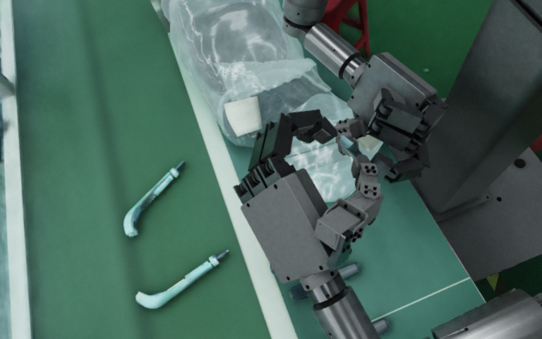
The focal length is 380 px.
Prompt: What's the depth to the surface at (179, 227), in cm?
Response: 73.5 cm.

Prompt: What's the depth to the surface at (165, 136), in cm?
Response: 83.0 cm.

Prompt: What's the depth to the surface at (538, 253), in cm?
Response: 95.5 cm.

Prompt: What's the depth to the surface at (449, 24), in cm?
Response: 181.1 cm.

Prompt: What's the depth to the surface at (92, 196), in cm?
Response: 79.1 cm.

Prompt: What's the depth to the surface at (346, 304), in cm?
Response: 38.5 cm.

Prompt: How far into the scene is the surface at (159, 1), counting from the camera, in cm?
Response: 87.3 cm.

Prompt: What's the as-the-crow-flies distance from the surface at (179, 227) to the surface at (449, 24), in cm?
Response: 169.7 cm.

